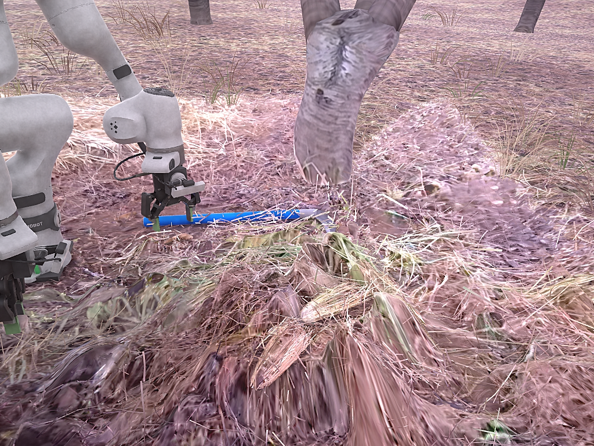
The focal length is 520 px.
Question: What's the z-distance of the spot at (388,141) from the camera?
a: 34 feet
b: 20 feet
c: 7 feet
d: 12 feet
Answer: c

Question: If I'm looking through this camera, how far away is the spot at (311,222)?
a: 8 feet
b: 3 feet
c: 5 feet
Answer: c

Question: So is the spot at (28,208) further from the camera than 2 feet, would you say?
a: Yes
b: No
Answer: a

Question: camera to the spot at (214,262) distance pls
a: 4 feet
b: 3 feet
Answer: a

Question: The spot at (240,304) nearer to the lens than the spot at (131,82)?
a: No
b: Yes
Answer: b

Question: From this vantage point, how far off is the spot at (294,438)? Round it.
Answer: 3 feet

